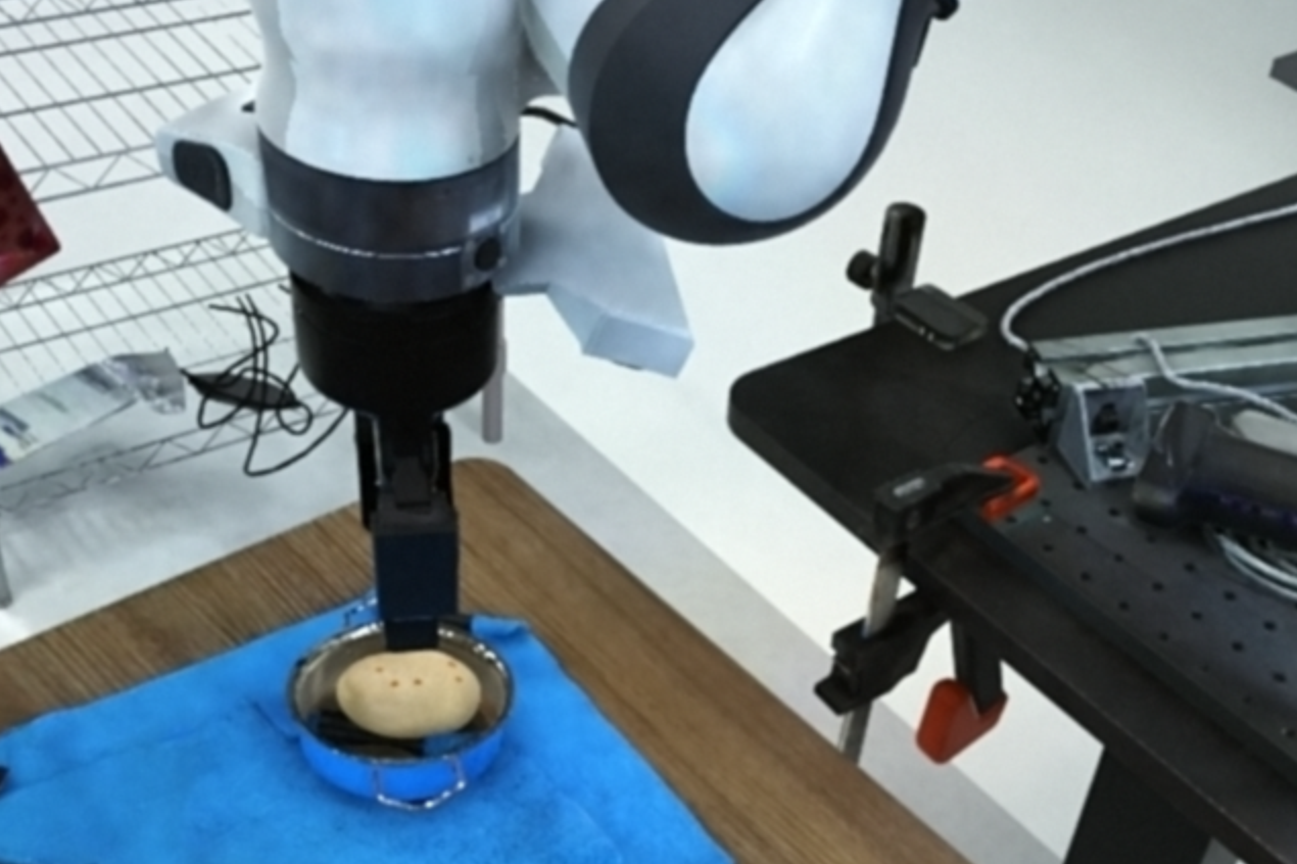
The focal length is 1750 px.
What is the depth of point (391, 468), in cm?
64.8
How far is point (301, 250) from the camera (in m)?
0.592
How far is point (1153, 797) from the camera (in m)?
0.892
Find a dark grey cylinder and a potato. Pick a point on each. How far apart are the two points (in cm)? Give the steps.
Dark grey cylinder: at (1246, 491), depth ≈ 84.1 cm
Potato: at (389, 707), depth ≈ 77.7 cm
Gap across the image ≈ 40.9 cm
Depth gap = 84.1 − 77.7 = 6.4 cm
Total distance = √(gap across the image² + depth gap²) = √(40.9² + 6.4²) = 41.4 cm
